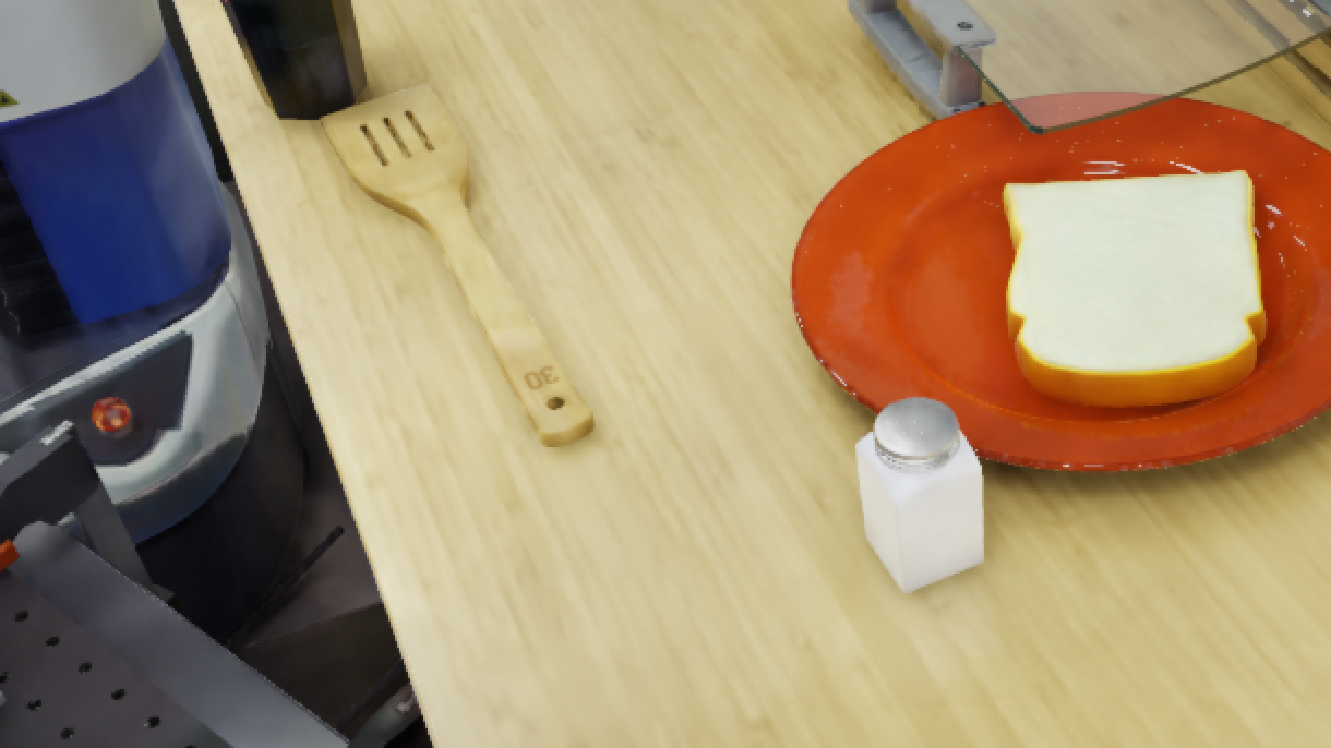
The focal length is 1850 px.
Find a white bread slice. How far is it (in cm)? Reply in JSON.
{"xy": [1179, 278], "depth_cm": 76.6}
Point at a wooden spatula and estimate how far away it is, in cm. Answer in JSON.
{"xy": [420, 190], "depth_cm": 88.8}
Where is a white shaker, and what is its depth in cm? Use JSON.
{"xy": [928, 533], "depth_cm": 66.6}
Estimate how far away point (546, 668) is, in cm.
67.2
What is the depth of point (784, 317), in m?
0.809
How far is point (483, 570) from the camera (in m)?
0.711
